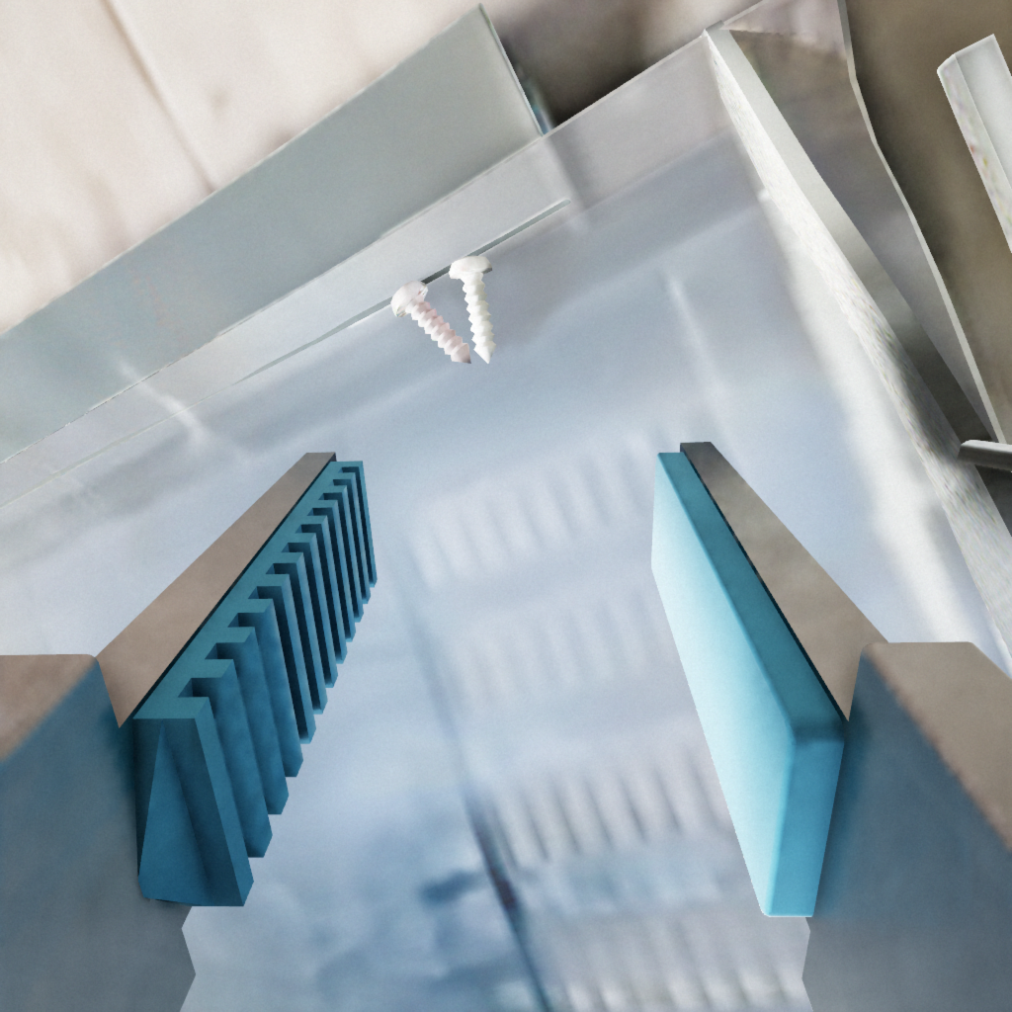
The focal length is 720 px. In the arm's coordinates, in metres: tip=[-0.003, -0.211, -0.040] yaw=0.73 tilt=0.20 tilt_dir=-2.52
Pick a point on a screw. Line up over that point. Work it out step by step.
Screw: at (410, 293)
Going straight down, the gripper lands at: (557, 432)
Offset right in the image: about -0.025 m
Offset up in the image: about 0.023 m
Image right, in the arm's axes = (cos(yaw), sin(yaw)) = (cos(0.73), sin(0.73)) = (0.745, 0.667)
Image up, in the arm's axes = (-sin(yaw), cos(yaw)) = (-0.667, 0.745)
Move = offset right * image right + offset up * image up = -0.025 * (0.745, 0.667) + 0.023 * (-0.667, 0.745) = (-0.034, 0.000) m
Goal = tip + move = (-0.003, -0.211) + (-0.034, 0.000) = (-0.037, -0.211) m
Length of the move = sqrt((-0.034)^2 + 0.000^2) = 0.034 m
Already lined up (within 0.02 m)? 0.034 >= 0.02, so no
